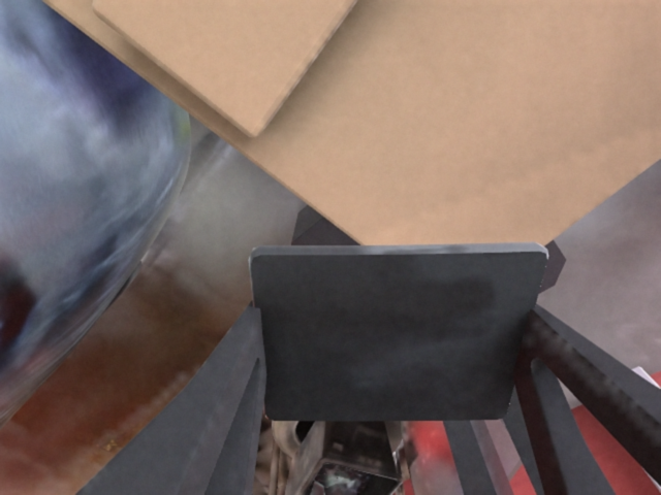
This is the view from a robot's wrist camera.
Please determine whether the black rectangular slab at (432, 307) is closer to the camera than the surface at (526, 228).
Yes.
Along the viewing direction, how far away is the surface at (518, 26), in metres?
0.165 metres.
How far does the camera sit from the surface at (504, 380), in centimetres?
9.8 centimetres.
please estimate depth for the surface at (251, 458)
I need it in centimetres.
8.3 centimetres.
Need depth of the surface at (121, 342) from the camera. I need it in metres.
1.476 metres.
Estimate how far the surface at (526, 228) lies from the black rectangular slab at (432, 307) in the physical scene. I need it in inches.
6.4 inches.
